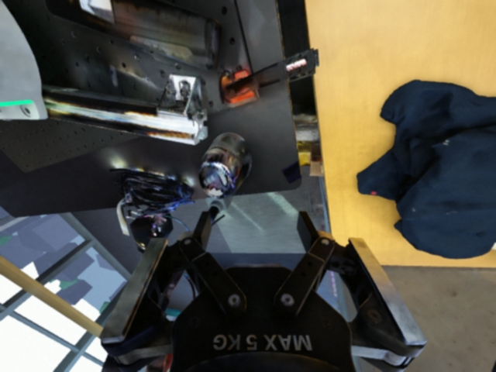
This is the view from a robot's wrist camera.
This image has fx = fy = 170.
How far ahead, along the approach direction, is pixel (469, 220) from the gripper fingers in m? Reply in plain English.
Estimated 0.025 metres.
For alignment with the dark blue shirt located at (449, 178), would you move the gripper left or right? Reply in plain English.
right
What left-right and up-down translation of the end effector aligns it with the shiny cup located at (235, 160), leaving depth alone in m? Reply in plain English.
Slide 0.023 metres left and 0.035 metres up.
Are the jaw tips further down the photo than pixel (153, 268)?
No.
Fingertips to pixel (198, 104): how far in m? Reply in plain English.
I'd put it at 0.156 metres.
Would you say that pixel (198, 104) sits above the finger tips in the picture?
Yes.
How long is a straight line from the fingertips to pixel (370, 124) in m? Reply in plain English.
I'd put it at 0.258 metres.
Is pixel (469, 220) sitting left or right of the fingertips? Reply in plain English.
For pixel (469, 220), it's right.
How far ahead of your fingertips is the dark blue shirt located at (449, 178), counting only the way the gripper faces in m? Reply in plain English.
Looks like 0.035 metres.
